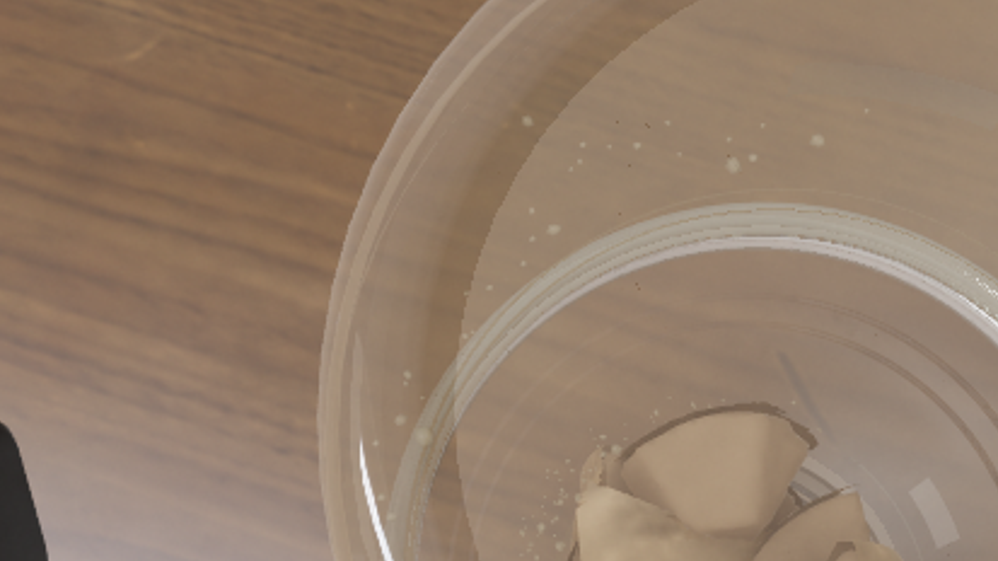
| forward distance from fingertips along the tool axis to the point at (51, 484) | 19.6 centimetres. |
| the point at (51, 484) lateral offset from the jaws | Left: 13.6 centimetres. |
